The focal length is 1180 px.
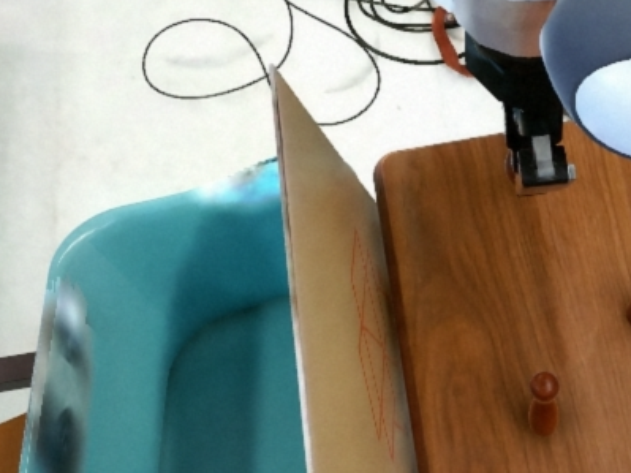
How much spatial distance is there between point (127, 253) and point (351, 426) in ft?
0.891

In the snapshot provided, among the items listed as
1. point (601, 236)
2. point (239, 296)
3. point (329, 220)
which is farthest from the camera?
point (239, 296)

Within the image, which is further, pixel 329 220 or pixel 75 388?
pixel 75 388

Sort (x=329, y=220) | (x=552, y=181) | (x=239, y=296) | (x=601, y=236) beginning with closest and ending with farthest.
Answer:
(x=552, y=181) → (x=329, y=220) → (x=601, y=236) → (x=239, y=296)

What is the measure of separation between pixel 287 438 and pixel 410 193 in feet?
0.718

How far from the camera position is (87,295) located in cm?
85.7

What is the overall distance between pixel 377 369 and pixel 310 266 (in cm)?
10.9

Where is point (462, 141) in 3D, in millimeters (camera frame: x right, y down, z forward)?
(107, -69, 858)

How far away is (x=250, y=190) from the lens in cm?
84.9

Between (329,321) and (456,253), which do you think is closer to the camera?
(329,321)

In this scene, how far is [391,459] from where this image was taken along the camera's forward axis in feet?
2.398

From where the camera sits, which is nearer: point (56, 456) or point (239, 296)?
point (56, 456)

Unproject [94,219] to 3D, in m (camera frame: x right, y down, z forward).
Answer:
(-0.156, -0.012, 0.844)

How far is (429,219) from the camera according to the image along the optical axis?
0.831 meters

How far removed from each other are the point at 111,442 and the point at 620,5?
0.550 m

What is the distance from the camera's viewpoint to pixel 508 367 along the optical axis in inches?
30.28

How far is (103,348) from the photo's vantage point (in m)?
0.872

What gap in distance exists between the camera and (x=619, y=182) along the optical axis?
82.1 cm

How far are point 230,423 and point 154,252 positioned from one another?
0.493 ft

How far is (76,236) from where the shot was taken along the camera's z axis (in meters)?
0.840

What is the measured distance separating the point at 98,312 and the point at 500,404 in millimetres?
304

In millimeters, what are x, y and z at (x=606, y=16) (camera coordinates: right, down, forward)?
(111, -84, 447)

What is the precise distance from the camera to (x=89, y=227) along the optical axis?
0.842 m
